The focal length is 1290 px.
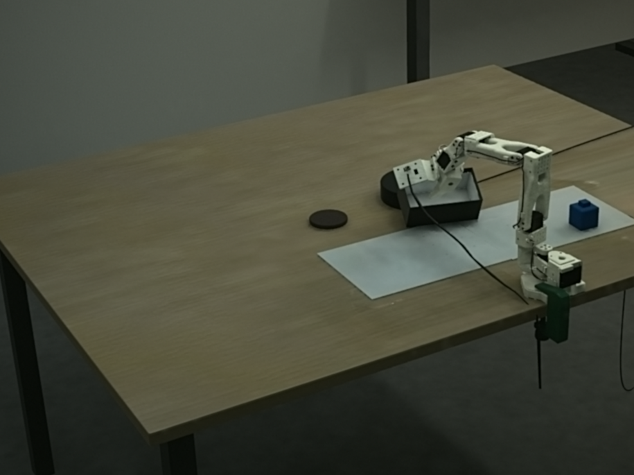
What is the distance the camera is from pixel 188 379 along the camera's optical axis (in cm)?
205.5

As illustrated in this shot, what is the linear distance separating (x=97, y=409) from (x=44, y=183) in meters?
0.790

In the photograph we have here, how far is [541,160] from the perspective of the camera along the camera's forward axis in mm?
2194

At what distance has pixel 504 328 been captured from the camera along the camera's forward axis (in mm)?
2202

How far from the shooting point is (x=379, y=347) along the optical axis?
2.120 metres

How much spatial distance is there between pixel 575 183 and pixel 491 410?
812 mm

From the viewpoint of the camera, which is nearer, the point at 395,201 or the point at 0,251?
the point at 395,201

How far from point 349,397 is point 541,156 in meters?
1.320

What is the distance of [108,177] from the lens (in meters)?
2.807

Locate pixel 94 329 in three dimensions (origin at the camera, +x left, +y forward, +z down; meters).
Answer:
(0.383, 2.209, 0.158)

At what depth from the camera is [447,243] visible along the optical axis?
2450mm

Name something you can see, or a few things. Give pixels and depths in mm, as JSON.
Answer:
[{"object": "blue block", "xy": [582, 208], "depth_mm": 2465}, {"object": "white paper sheet", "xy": [390, 262], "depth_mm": 2387}]

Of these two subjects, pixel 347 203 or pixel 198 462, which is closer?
pixel 347 203

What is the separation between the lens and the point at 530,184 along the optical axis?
7.225 feet

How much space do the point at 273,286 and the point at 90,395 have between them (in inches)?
48.95

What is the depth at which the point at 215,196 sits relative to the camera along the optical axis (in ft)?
8.846

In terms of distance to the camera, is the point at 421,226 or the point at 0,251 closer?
the point at 421,226

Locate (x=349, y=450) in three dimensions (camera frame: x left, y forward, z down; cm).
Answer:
(-7.8, 314.0, 52.0)
